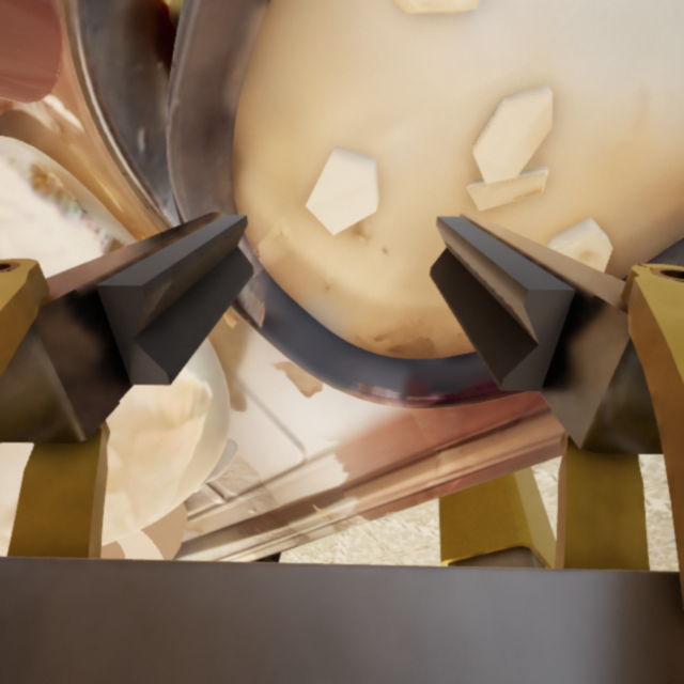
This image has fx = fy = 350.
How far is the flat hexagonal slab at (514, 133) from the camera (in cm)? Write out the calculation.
Real span ≈ 2.8 cm
Edges: (489, 116), (537, 148)
Apparent span = √((537 − 489)² + (148 − 116)²) = 58 px
Depth = focal length × real span / apparent span = 350 × 2.8 / 58 = 16.9 cm
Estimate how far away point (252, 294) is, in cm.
21.8
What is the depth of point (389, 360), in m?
0.24
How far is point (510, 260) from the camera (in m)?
0.07
